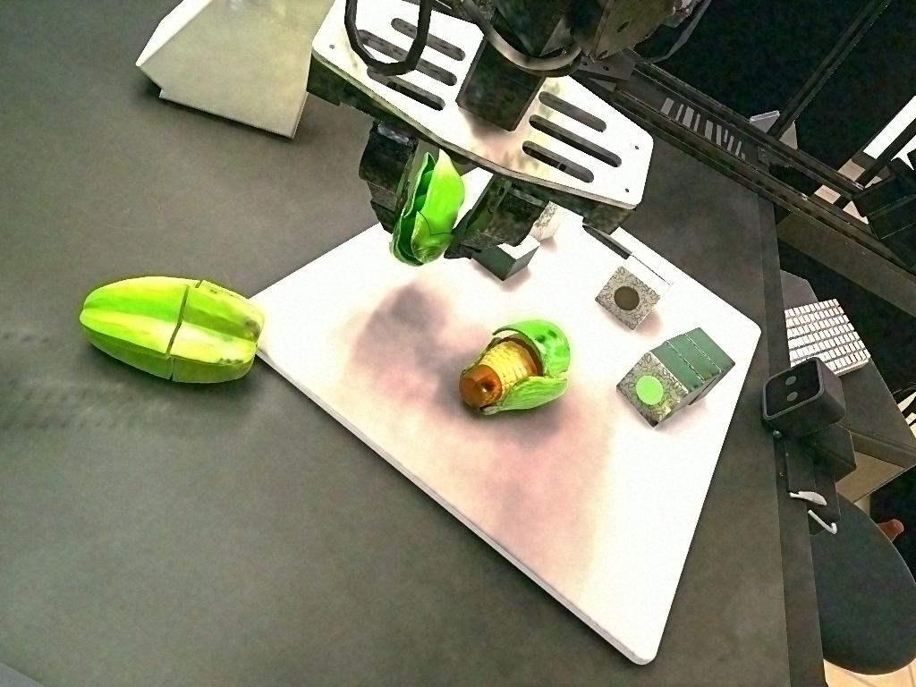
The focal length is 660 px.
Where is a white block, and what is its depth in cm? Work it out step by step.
Location: (620, 292)
Edge pixels: (613, 315), (650, 270)
Size in pixels = √((650 - 613)² + (315 - 270)²) = 58 px
True size ≈ 4.1 cm
Depth = focal length × true size / size in pixels = 660 × 4.1 / 58 = 46.7 cm
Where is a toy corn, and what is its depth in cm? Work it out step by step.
Location: (545, 338)
Edge pixels: (516, 322), (568, 366)
Size in pixels = √((568 - 516)² + (366 - 322)²) = 68 px
True size ≈ 4.0 cm
Depth = focal length × true size / size in pixels = 660 × 4.0 / 68 = 38.8 cm
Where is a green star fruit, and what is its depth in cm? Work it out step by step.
Location: (239, 323)
Edge pixels: (203, 382), (231, 291)
Size in pixels = √((231 - 203)² + (382 - 291)²) = 95 px
True size ≈ 4.5 cm
Depth = focal length × true size / size in pixels = 660 × 4.5 / 95 = 31.3 cm
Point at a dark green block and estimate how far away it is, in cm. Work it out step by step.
Location: (661, 372)
Edge pixels: (635, 406), (683, 360)
Size in pixels = √((683 - 635)² + (406 - 360)²) = 66 px
True size ≈ 4.2 cm
Depth = focal length × true size / size in pixels = 660 × 4.2 / 66 = 42.0 cm
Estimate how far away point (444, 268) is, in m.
0.445
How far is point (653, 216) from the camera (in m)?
0.649
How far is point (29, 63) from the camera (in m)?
0.429
